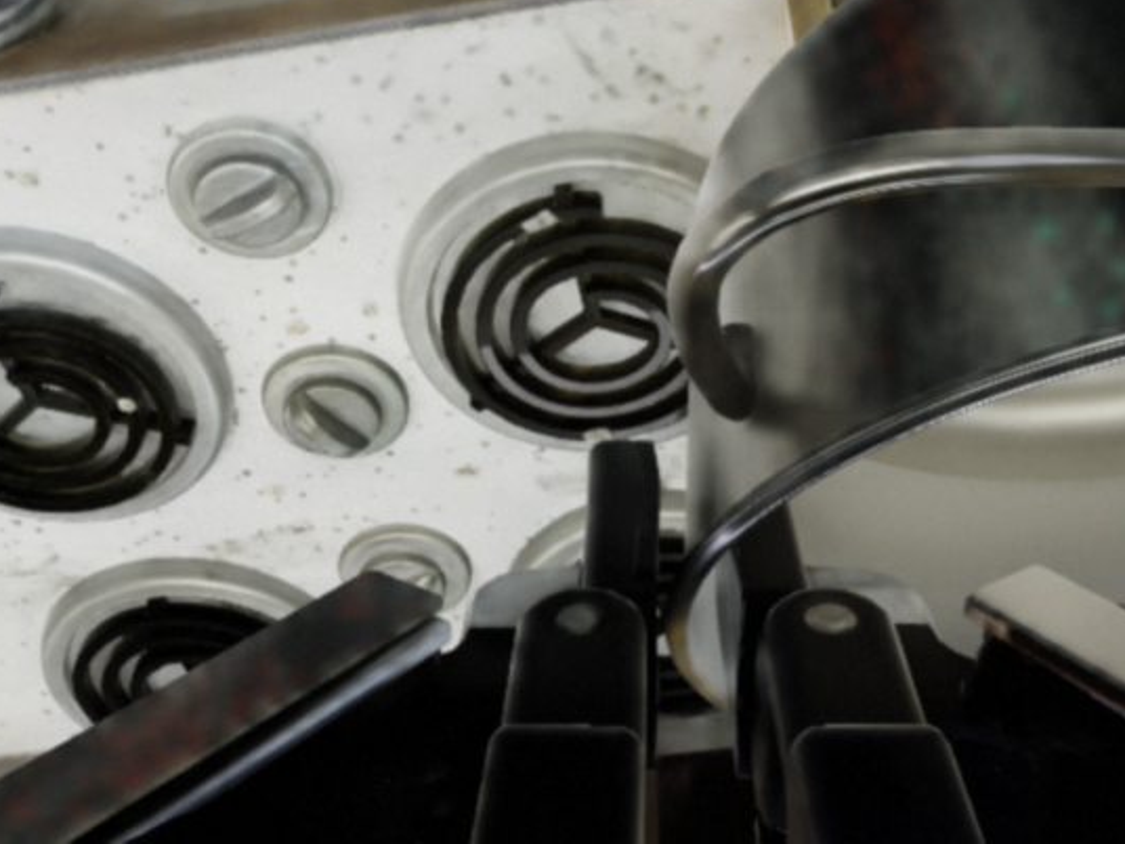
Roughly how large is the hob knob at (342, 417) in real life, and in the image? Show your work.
Actual size ≈ 3.4 cm
Edge pixels: (285, 403), (379, 427)
Apparent size = √((379 - 285)² + (427 - 403)²) = 97 px
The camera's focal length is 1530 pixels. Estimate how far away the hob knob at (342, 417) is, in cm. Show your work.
Distance = focal length × actual size / apparent size = 1530 × 3.4 / 97 = 53.6 cm
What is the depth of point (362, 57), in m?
0.470
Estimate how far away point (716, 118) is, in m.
0.485
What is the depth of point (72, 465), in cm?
55.8
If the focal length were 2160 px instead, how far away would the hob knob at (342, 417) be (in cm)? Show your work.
Distance = focal length × actual size / apparent size = 2160 × 3.4 / 97 = 75.7 cm
